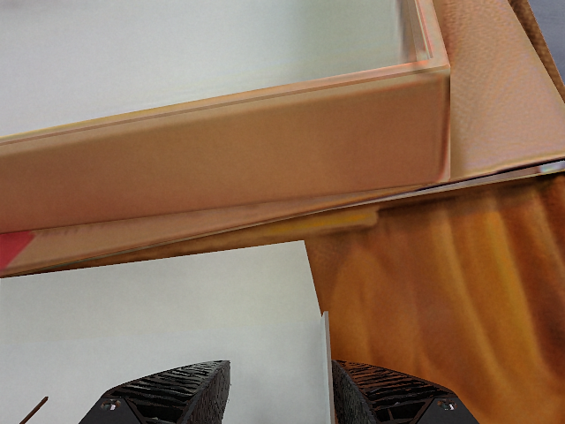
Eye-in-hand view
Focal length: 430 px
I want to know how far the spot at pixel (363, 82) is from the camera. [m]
It's 0.145 m away.
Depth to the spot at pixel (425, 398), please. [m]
Maybe 0.112 m.
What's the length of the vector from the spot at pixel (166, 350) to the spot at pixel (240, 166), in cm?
Straight line: 8.7 cm.
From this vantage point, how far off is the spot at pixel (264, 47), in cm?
Approximately 25.3 cm.
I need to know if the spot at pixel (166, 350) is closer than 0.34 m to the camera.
yep
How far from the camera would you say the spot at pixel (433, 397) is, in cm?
About 11.3 cm.
